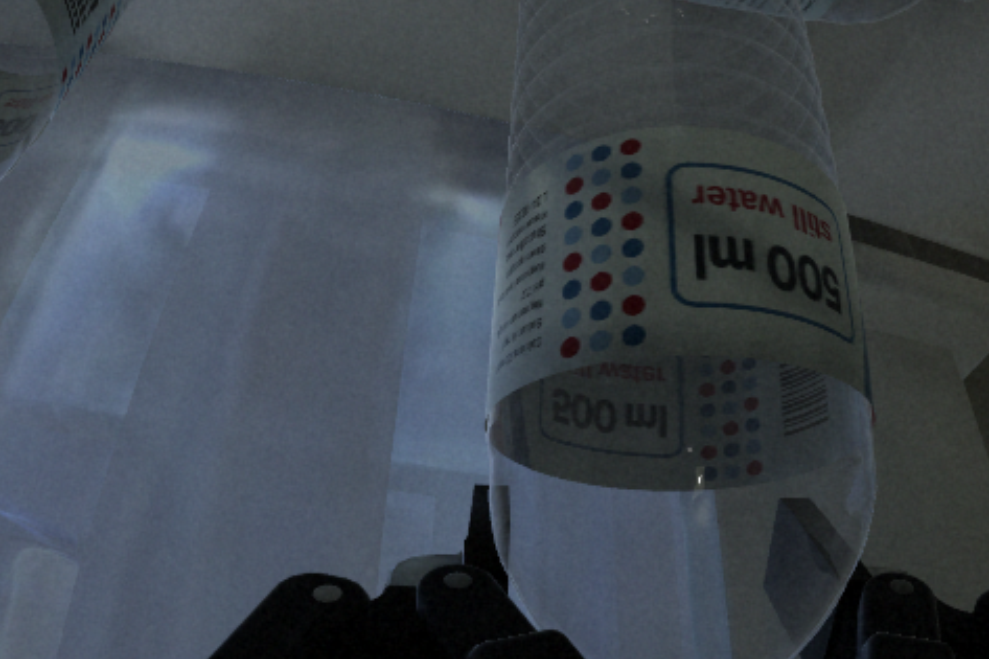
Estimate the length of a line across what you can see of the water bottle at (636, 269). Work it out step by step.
Actual size: about 5.7 cm
Opposite edges: (496, 269), (855, 269)
Size in pixels = 855 - 496 = 359 px
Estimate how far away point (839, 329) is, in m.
0.115
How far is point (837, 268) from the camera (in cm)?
12.0
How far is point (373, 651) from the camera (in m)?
0.108
